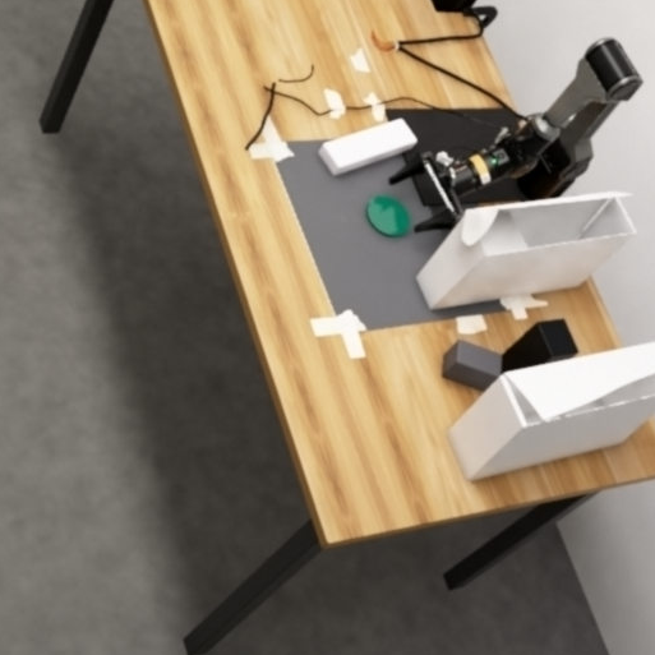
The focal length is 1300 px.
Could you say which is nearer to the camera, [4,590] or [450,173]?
[450,173]

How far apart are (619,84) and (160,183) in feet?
4.334

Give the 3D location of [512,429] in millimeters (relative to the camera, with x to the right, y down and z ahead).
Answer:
(288, 159, 2022)

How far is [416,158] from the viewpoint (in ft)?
7.695

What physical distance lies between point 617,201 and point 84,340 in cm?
118.8

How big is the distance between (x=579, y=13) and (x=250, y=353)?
1.068 meters

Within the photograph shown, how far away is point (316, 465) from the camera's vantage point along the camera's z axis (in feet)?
6.705

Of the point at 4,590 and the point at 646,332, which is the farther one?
the point at 646,332

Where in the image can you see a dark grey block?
[467, 369]

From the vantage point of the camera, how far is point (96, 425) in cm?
275.3

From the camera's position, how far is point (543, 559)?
3049 mm

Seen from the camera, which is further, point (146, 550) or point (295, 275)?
point (146, 550)

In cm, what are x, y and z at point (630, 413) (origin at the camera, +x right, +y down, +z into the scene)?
(50.9, 14.4, 217.5)

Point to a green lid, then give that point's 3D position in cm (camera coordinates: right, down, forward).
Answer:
(387, 213), at (10.9, -20.6, 235.6)

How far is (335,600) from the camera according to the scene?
9.115 feet

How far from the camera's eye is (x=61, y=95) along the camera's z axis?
9.683ft

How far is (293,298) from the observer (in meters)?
2.186

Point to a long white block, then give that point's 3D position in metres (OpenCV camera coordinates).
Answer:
(383, 135), at (0.105, -0.357, 2.418)

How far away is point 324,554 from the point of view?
9.259 feet

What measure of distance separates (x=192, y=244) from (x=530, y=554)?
107.7 cm
